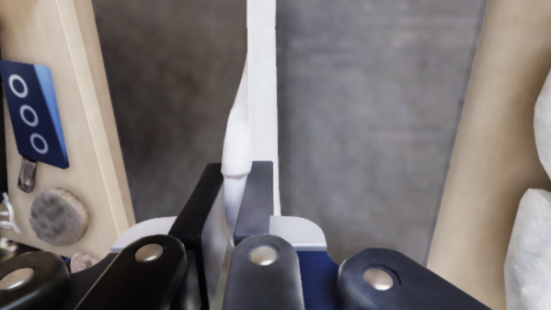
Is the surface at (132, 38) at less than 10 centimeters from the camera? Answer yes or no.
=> No.
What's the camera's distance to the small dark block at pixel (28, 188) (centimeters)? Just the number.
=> 29.9
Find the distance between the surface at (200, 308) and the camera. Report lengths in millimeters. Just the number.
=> 65
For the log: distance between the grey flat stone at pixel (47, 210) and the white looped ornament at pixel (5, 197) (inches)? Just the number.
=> 2.5
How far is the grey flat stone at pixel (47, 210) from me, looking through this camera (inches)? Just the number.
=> 11.7
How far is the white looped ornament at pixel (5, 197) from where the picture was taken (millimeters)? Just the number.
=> 319
